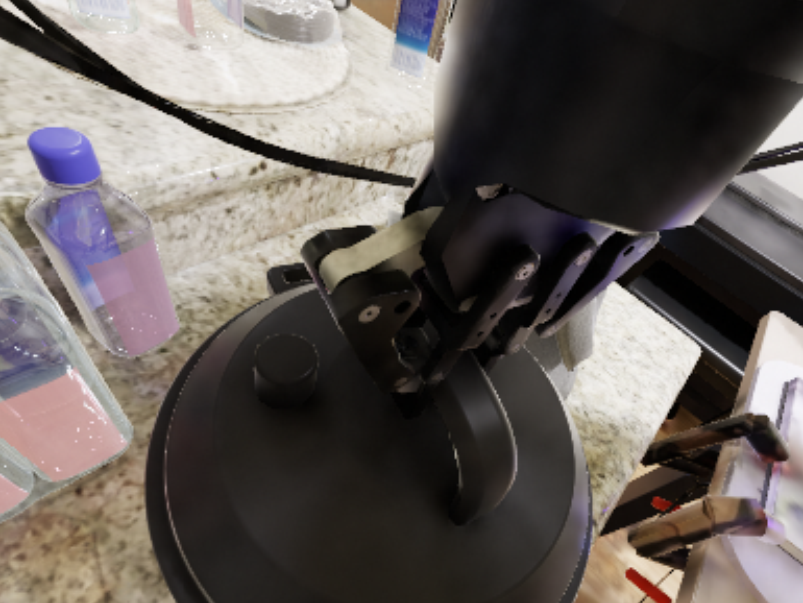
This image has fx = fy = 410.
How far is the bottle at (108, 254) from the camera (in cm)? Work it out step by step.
True span ≈ 17.3 cm
Edge pixels: (37, 129), (160, 345)
Span in pixels = √((160 - 37)² + (345 - 129)²) = 249 px
Depth = focal length · true span / span in pixels = 410 · 17.3 / 249 = 28.5 cm
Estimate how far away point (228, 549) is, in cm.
18.1
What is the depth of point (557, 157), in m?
0.079
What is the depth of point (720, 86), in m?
0.066
